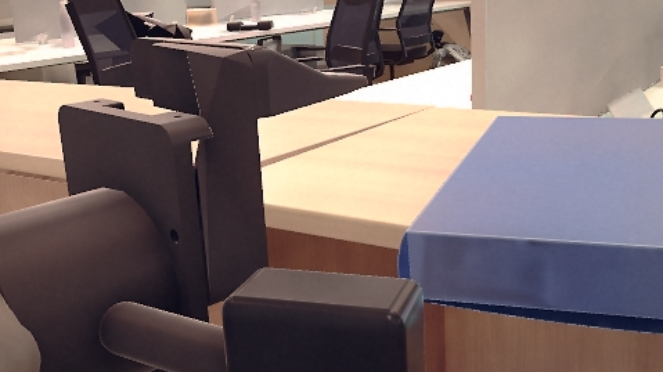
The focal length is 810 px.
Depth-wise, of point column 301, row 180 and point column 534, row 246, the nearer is point column 534, row 246.
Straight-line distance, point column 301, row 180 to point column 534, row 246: 11.9 in.
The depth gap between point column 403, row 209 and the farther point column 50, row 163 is 7.5 in.
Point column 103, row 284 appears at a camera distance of 8.3 in.
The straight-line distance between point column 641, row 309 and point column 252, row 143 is 9.0 in.
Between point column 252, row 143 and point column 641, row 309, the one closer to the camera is point column 252, row 143.
